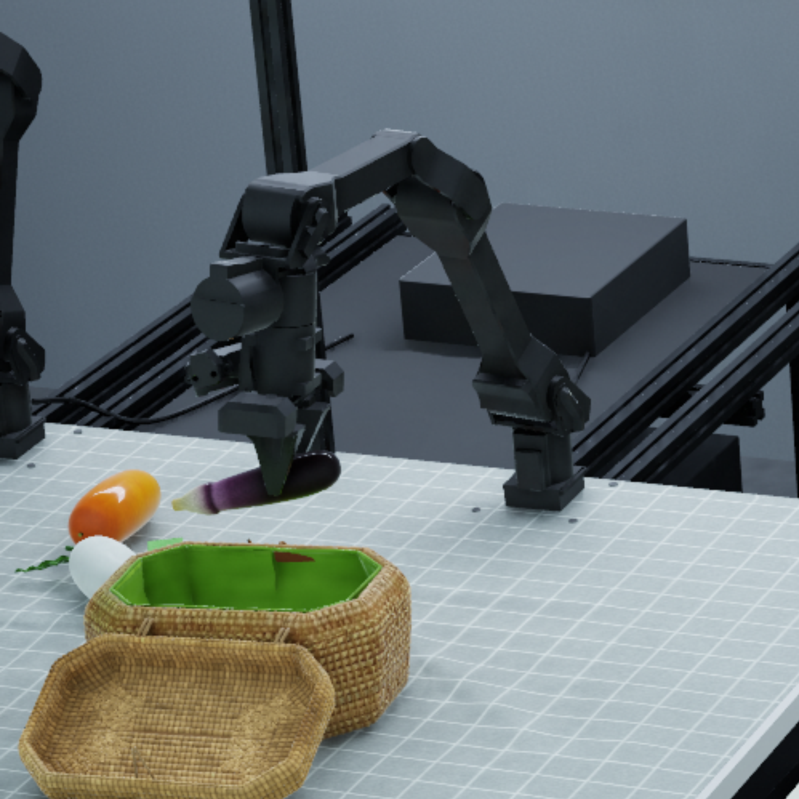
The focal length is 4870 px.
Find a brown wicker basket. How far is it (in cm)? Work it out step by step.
Pixel: (309, 663)
Edge pixels: (52, 663), (403, 688)
Size in the image = sqrt((403 - 52)^2 + (688 - 663)^2) = 352 px
Actual size ≈ 31.0 cm
Depth = focal length * actual size / size in the image = 4870 * 31.0 / 352 = 428.9 cm
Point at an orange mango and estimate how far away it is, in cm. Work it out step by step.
Pixel: (133, 505)
Edge pixels: (96, 486), (132, 534)
Size in the image = sqrt((132 - 96)^2 + (534 - 486)^2) = 60 px
Actual size ≈ 5.8 cm
Depth = focal length * actual size / size in the image = 4870 * 5.8 / 60 = 470.8 cm
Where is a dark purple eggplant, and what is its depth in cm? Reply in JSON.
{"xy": [218, 493], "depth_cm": 436.5}
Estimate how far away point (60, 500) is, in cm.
483.5
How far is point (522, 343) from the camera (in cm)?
463.5
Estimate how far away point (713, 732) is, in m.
4.233
